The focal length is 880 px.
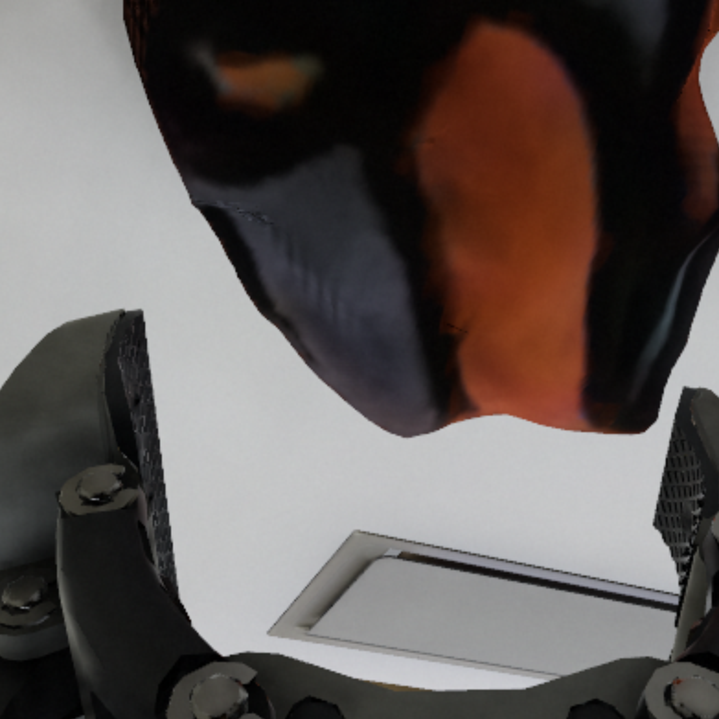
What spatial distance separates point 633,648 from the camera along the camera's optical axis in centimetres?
55.0

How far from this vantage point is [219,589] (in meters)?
0.493

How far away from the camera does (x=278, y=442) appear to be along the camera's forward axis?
37.9 centimetres

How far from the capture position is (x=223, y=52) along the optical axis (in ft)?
0.534

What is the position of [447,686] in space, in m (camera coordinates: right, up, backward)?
(0.059, -0.215, -0.610)

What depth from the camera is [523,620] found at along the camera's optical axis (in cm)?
51.9

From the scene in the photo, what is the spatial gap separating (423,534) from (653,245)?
28.4 cm

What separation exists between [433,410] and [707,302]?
0.154 metres

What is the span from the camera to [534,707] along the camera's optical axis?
86mm

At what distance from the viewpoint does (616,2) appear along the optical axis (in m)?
0.153

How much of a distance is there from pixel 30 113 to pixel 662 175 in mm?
174

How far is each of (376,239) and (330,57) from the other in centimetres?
3.7

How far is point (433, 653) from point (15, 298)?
35.9cm

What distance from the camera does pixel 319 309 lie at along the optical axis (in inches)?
8.27

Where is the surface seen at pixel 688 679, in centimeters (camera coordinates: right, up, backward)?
(2.9, -2.8, -8.2)

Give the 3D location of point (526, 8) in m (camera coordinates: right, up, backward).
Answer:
(0.031, 0.065, -0.157)

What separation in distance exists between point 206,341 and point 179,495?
0.115 m

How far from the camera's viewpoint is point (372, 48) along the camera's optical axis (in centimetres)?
15.9
